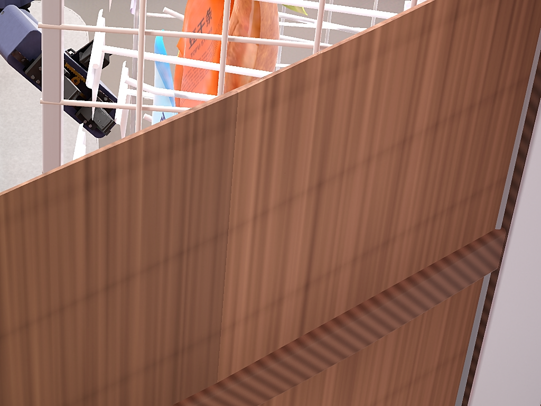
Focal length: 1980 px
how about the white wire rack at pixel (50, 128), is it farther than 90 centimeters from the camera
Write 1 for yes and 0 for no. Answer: 1
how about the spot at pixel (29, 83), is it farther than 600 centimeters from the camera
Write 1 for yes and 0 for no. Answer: 0
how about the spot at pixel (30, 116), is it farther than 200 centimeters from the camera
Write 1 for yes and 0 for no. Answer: 1
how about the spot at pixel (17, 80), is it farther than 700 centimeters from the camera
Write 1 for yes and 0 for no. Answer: 0
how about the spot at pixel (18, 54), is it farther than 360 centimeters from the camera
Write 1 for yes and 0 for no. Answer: 0
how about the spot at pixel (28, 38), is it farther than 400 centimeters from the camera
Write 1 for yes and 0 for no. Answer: 0
